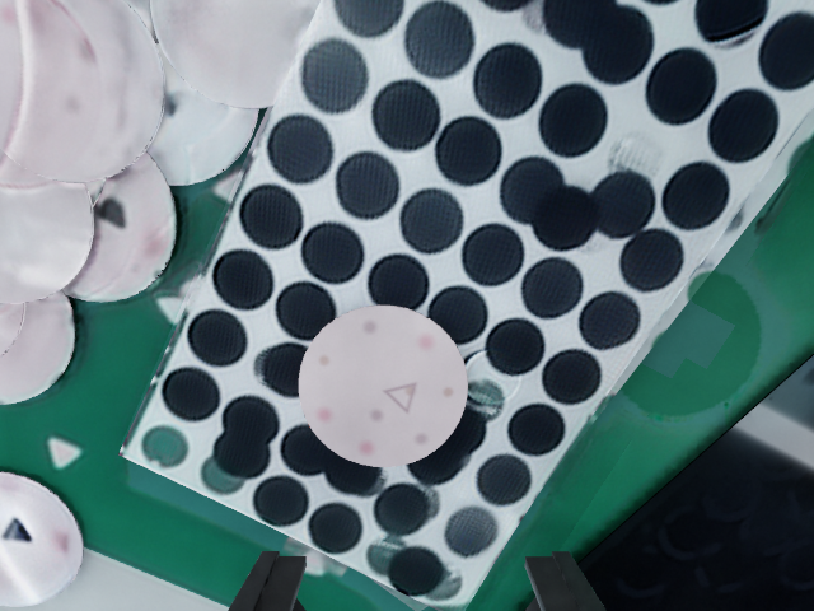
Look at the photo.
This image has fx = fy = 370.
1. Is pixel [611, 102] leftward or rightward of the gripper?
Right.
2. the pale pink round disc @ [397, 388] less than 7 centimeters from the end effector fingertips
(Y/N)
Y.
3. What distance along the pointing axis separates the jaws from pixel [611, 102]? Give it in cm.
Something like 0.9 centimeters.
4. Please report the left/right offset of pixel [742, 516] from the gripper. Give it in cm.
Estimate: 10.8 centimeters to the right.
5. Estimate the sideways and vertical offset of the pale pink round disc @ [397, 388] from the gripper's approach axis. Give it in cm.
You'd move 0.5 centimeters to the left and 5.2 centimeters up.
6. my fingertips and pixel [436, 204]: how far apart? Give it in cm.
It measures 10.5 centimeters.
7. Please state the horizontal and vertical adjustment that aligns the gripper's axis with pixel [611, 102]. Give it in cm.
The sideways and vertical offset from the gripper's axis to pixel [611, 102] is 5.0 centimeters to the right and 13.0 centimeters up.
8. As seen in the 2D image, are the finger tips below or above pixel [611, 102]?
The finger tips appear below pixel [611, 102] in the 2D image.
